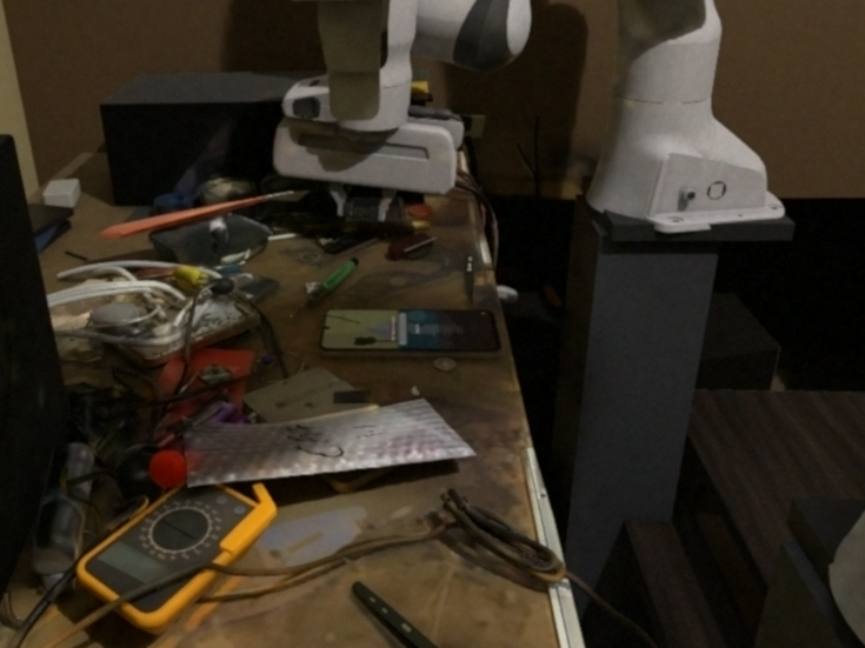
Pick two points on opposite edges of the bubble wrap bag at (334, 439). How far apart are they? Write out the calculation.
True size: about 19.3 cm
Endpoints: (184, 455), (449, 427)
Size in pixels = sqrt((449 - 184)^2 + (455 - 427)^2) = 266 px
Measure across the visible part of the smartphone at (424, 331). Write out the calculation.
True size: about 16.3 cm
Endpoints: (321, 331), (498, 331)
Size in pixels = 498 - 321 = 177 px
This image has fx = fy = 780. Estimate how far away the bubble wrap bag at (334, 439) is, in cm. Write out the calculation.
Distance = focal length * true size / size in pixels = 780 * 19.3 / 266 = 56.6 cm
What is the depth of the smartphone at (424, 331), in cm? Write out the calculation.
Distance = focal length * true size / size in pixels = 780 * 16.3 / 177 = 71.8 cm
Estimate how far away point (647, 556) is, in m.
1.038
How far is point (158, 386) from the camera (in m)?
0.646
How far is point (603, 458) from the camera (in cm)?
106.0
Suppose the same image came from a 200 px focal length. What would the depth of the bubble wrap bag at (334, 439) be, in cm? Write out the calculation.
Distance = focal length * true size / size in pixels = 200 * 19.3 / 266 = 14.5 cm
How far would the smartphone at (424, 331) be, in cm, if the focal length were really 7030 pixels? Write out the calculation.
Distance = focal length * true size / size in pixels = 7030 * 16.3 / 177 = 647.4 cm
